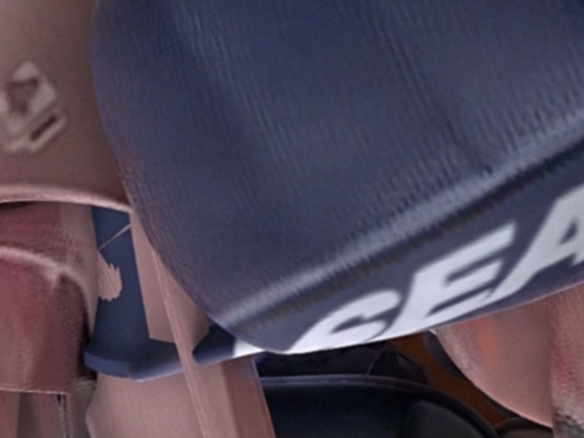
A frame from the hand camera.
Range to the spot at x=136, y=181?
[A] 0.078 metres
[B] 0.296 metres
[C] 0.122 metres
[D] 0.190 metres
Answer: C
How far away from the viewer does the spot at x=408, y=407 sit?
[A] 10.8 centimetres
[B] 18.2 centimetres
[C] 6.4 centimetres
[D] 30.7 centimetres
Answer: D
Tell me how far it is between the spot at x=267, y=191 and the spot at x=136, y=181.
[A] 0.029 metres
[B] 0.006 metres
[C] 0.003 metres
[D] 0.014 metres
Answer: A
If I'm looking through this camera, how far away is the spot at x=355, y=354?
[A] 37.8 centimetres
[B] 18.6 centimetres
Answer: A
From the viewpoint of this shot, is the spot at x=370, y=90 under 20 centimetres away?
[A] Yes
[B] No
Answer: A
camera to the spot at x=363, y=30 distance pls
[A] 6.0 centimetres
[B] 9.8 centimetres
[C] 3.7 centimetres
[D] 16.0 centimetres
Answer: B
